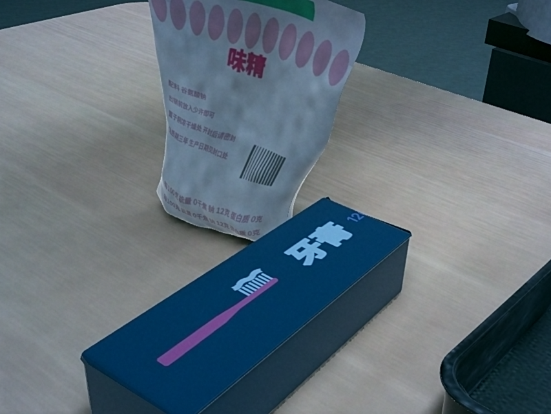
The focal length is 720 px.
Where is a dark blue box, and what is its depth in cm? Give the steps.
Location: (327, 253)
Opposite edges: (215, 266), (294, 390)
Apparent size = √((294 - 215)² + (390 - 266)²) = 147 px
Physical size ≈ 6.5 cm
Depth = focal length × physical size / apparent size = 720 × 6.5 / 147 = 31.8 cm
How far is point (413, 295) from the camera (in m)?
0.382
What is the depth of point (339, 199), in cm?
46.3
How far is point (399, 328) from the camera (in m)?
0.358
